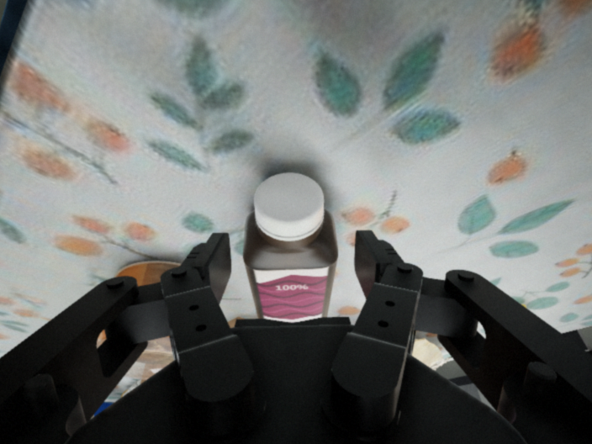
Prompt: Tell me whether the jaws would still fall short of the spot at pixel (239, 198) once pushed 7 cm along their axis. Reply YES or NO.
Response: NO

Prompt: Tell me whether the jaws would still fall short of the spot at pixel (88, 167) once pushed 2 cm along their axis. Reply YES or NO.
Response: YES

Prompt: Across and up/down, how far is the spot at pixel (239, 198) from where the TCP is pointing? Answer in a sentence.
Response: To center the spot at pixel (239, 198) on the tool axis, the gripper moves 3.3 cm left and 1.1 cm up.

